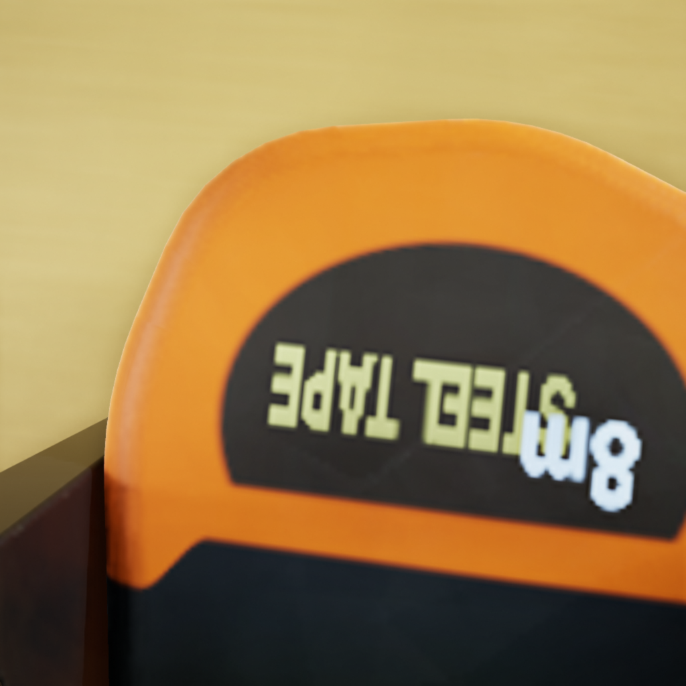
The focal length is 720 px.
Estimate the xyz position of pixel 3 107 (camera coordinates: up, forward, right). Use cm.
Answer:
(4.3, 13.0, -6.1)

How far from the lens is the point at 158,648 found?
7.5 cm

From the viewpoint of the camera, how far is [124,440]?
0.078 m

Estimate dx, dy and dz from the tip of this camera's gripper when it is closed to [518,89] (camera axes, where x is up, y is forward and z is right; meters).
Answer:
(0.055, 0.015, 0.017)

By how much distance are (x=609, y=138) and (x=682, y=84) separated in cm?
1.5

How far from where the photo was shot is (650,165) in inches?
4.80

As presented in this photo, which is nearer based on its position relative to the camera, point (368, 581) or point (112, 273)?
point (368, 581)

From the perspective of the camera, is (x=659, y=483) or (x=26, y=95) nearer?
(x=659, y=483)

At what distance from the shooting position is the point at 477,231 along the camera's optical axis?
0.252 feet

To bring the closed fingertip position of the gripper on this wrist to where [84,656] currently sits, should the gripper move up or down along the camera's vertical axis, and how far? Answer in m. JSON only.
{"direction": "down", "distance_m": 0.023}

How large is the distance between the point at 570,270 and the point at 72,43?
0.102m

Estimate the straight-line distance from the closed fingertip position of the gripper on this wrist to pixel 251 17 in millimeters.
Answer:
78

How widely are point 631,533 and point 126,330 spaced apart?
0.087 m

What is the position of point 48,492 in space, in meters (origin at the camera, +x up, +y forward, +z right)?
(-0.015, 0.074, -0.030)

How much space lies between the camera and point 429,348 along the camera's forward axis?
0.076m

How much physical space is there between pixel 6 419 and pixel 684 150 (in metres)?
0.125

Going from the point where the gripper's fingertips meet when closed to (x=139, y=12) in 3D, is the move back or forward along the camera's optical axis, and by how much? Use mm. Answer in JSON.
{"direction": "forward", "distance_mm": 20}

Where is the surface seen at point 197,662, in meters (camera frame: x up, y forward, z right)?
(-0.033, 0.075, -0.015)

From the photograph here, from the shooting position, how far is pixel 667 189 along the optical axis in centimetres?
7.8

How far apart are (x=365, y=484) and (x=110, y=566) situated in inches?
1.15

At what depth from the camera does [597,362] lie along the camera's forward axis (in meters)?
0.075

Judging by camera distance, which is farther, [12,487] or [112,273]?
[112,273]

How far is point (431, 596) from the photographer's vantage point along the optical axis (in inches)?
2.90

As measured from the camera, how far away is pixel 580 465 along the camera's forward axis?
7.4 cm
